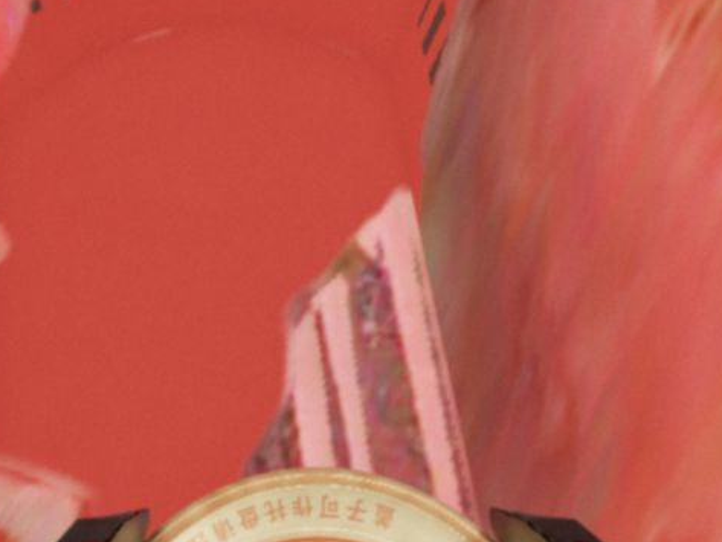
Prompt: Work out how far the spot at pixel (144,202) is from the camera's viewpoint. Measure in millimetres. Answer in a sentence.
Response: It's 400 mm away.

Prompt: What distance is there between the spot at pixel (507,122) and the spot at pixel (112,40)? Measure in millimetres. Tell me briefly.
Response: About 250 mm apart.

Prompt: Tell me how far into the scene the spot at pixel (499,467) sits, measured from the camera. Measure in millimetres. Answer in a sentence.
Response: The camera is 331 mm from the spot at pixel (499,467).

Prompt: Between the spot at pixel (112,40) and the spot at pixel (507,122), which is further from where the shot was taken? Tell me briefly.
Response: Farther: the spot at pixel (112,40)

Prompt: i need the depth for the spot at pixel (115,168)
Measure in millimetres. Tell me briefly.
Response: Around 407 mm.

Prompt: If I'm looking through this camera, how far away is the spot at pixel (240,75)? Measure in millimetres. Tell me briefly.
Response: Somewhere near 438 mm.

